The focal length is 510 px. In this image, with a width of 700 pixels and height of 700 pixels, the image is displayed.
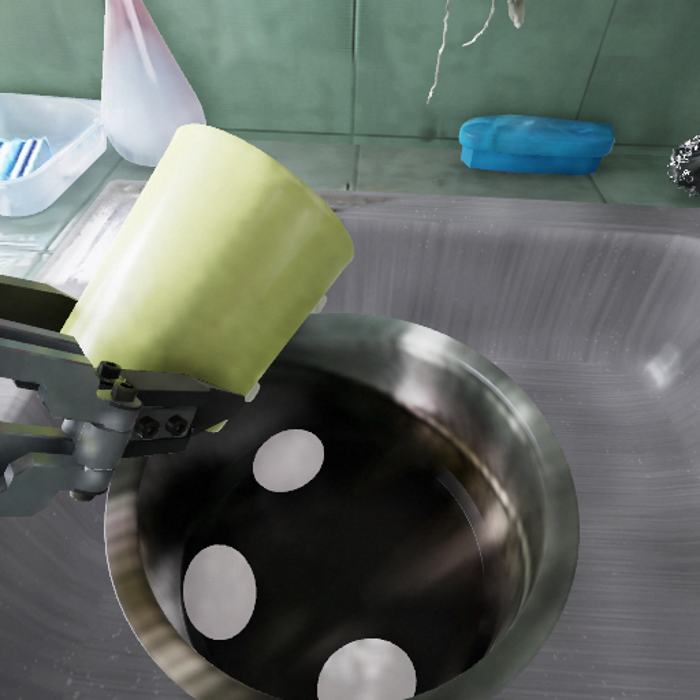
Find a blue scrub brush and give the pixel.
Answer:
[550, 151]

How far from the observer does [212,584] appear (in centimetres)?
28.9

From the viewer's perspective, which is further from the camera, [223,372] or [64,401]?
[223,372]

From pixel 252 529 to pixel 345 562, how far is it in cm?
6.9

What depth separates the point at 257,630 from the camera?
310mm

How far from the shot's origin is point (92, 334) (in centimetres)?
16.0

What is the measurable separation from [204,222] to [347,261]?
0.060m

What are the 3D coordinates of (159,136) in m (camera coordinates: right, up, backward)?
(-0.154, 0.173, -0.412)

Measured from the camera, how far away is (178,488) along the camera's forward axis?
31.1 centimetres

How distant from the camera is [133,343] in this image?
6.22 inches

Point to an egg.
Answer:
[304, 457]

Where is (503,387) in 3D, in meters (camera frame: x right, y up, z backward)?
(0.090, -0.022, -0.297)

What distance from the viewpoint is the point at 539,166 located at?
1.443 feet

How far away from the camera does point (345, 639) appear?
308 mm

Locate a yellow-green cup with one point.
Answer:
(190, 239)

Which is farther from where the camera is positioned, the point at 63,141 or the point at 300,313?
the point at 63,141

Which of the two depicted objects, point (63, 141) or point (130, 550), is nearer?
point (130, 550)

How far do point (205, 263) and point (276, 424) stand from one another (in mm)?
238

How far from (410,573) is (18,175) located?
1.321ft

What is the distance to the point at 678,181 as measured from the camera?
1.391 ft
